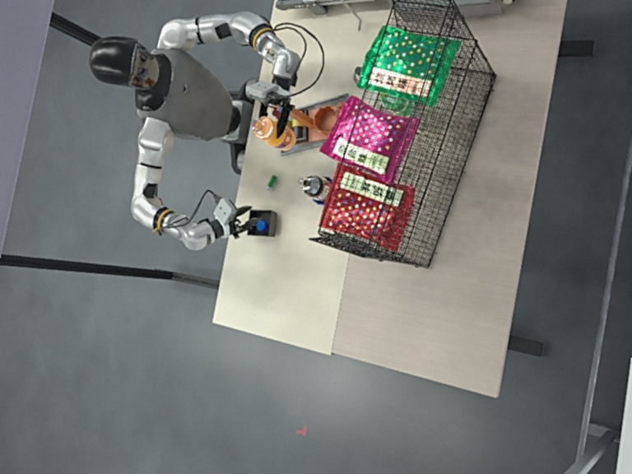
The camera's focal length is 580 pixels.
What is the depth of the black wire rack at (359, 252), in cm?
125.5
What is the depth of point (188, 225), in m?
1.49
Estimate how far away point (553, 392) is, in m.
1.97
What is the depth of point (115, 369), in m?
2.96
